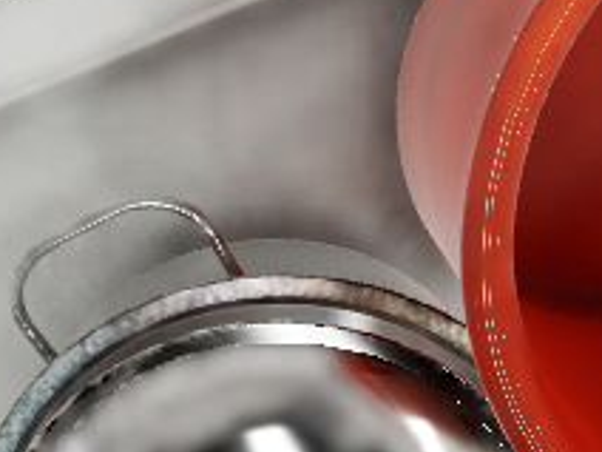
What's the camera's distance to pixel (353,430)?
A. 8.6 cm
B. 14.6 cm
B
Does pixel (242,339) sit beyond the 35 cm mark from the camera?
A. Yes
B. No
B
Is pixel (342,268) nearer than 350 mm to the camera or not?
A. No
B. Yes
B
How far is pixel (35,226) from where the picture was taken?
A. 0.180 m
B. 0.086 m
A
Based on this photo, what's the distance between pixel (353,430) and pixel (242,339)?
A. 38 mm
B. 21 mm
B
